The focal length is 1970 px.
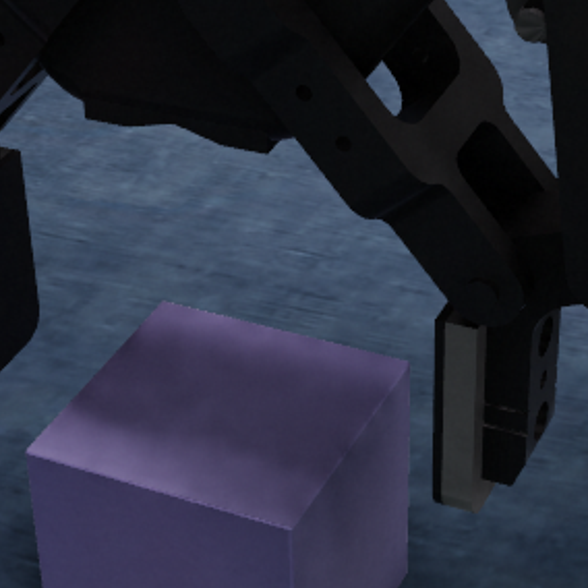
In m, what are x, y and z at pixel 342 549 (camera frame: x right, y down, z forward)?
(0.008, 0.044, 0.338)

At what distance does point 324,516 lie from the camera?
325 millimetres

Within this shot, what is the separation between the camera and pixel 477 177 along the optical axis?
30.0cm

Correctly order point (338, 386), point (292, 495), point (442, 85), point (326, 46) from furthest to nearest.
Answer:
1. point (338, 386)
2. point (292, 495)
3. point (442, 85)
4. point (326, 46)

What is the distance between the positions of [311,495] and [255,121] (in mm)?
66

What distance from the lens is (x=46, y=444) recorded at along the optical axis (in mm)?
331

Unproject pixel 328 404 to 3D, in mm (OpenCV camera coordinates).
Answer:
(6, 19, 339)

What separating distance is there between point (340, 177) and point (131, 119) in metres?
0.038

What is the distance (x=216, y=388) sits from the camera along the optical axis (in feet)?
1.128

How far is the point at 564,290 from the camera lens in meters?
0.286

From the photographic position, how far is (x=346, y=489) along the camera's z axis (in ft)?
1.091

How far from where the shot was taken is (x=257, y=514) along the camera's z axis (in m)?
0.315

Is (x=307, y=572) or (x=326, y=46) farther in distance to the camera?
(x=307, y=572)

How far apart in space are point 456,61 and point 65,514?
103mm

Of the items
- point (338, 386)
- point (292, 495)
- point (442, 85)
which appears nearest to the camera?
point (442, 85)

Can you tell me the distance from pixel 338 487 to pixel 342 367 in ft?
0.090

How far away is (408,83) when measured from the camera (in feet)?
0.987

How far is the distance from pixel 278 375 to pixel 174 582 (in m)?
0.041

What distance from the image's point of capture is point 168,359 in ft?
1.152

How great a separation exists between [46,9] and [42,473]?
0.283 feet

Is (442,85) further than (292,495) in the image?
No

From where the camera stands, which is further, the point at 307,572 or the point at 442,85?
the point at 307,572

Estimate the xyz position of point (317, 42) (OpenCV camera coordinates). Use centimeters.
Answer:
(0.3, -3.4, 27.1)
